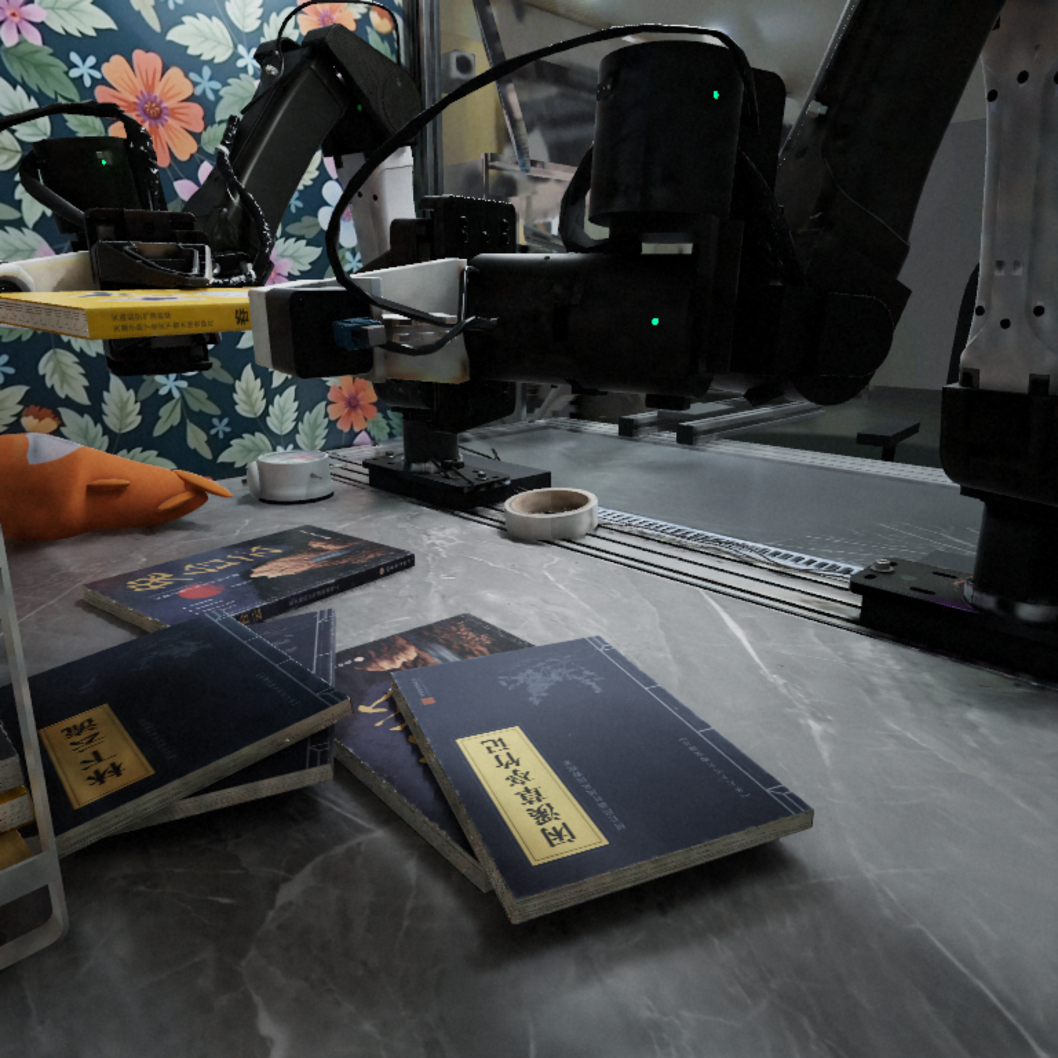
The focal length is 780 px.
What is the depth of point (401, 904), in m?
0.294
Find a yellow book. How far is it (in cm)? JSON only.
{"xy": [132, 307], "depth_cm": 31.7}
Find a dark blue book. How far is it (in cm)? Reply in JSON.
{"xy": [94, 752], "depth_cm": 35.4}
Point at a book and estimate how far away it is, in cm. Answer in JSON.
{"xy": [303, 766], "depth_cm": 33.7}
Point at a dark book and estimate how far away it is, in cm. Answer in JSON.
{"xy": [251, 586], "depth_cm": 58.8}
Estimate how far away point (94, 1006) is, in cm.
25.1
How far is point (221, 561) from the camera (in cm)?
64.4
